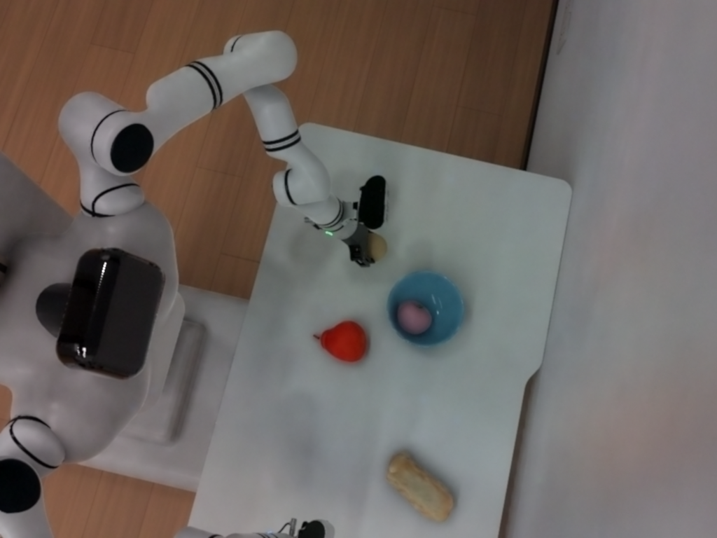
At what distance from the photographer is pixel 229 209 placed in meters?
2.41

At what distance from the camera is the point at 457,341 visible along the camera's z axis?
1572 millimetres

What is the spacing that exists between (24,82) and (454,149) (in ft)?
4.55

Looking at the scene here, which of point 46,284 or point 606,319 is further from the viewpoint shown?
point 606,319

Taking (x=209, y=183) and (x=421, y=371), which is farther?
(x=209, y=183)

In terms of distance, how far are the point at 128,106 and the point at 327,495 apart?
1.52 metres

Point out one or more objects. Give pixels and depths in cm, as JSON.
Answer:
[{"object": "pink peach", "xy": [418, 317], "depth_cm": 151.7}, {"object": "red pear shaped fruit", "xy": [353, 349], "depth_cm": 150.9}]

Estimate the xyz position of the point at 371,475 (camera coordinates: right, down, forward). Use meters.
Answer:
(0.025, 0.397, 1.506)

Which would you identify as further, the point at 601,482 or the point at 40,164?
the point at 40,164

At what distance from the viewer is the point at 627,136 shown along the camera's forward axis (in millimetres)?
1319

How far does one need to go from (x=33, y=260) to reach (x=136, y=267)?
19.2 centimetres

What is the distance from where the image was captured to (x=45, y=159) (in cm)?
243.7

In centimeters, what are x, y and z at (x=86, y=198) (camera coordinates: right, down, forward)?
(-35.7, -9.2, 102.8)

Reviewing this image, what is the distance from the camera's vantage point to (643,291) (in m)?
1.06

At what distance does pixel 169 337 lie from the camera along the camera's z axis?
118.9 cm

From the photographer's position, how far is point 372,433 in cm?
152.5

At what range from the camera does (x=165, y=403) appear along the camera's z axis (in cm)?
191.2

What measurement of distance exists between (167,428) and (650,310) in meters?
1.27
